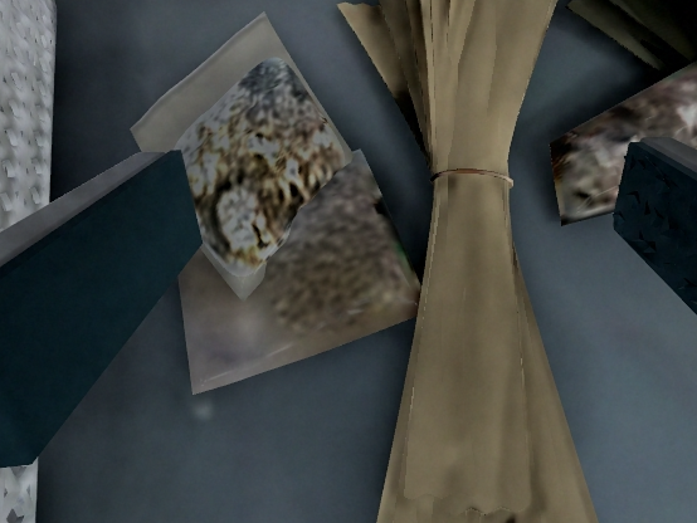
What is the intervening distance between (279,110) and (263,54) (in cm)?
4.1

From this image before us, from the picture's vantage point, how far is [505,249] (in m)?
0.152

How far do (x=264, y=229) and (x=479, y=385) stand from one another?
0.282 feet

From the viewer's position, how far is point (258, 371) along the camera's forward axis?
15.8 centimetres

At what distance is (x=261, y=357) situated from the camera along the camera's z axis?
0.158 metres

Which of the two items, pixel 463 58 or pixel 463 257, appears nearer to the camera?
pixel 463 257

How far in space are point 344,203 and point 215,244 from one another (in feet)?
0.150

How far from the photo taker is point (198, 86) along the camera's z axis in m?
0.202

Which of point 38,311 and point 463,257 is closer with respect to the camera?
point 38,311

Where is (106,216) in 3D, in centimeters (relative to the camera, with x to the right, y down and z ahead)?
(-3.3, -0.7, 6.9)

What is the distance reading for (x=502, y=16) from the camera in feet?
0.590

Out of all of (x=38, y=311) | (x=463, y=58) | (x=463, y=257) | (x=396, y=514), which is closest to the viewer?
(x=38, y=311)

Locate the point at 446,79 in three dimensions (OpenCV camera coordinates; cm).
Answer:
(3.7, -6.9, 17.2)

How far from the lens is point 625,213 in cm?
8.6

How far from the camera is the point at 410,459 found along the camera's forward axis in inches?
5.30

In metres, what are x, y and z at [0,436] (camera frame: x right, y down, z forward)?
(-0.035, 0.018, 0.054)

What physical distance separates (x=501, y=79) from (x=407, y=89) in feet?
0.123

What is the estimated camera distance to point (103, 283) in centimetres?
6.9

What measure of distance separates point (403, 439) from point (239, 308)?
0.068 metres

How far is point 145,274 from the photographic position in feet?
0.261

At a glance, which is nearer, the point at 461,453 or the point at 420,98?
the point at 461,453

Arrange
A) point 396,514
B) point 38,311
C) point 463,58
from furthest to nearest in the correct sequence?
point 463,58, point 396,514, point 38,311

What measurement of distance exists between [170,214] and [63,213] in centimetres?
2.1
